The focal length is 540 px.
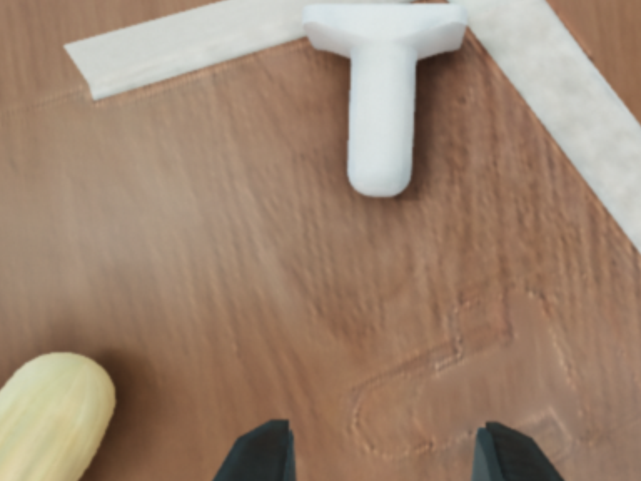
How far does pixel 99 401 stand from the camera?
16.8 cm

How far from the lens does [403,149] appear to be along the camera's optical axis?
6.34 inches

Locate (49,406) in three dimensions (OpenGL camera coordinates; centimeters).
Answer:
(-7.8, -4.8, -15.9)

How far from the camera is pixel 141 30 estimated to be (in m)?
0.20

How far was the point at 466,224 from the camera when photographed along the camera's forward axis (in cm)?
17.4

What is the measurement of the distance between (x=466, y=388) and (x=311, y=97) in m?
0.11

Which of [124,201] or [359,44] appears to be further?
[124,201]

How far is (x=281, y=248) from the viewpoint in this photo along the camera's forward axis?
18.3 cm

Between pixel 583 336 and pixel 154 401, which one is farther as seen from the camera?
pixel 154 401

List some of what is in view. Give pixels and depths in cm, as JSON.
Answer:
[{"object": "pale yellow ribbed vegetable", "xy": [9, 453], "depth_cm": 15.8}]

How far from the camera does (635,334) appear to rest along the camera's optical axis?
0.535ft

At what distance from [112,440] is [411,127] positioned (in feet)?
0.48

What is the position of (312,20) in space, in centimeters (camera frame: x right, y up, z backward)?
(-0.2, 6.3, -15.9)

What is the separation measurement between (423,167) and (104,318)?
0.399 ft

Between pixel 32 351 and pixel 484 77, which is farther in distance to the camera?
pixel 32 351

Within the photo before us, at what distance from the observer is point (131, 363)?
0.624 ft

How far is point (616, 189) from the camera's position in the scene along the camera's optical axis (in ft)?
0.55

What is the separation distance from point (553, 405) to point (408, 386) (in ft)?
0.15
